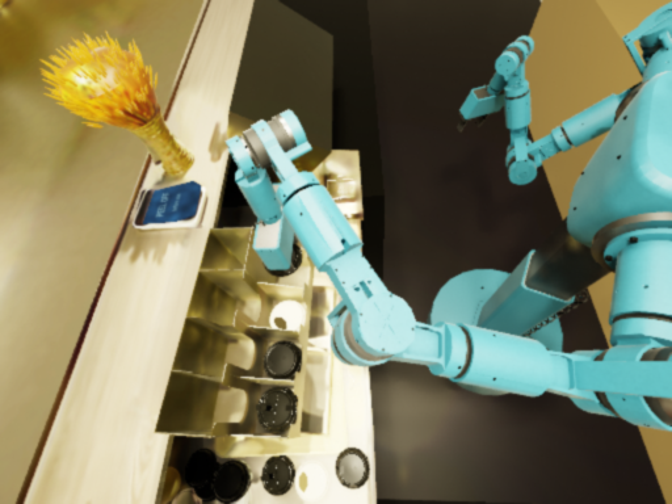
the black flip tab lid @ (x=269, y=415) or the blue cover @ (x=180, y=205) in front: black flip tab lid
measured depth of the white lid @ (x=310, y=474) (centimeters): 83.1
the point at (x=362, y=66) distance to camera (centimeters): 161.2
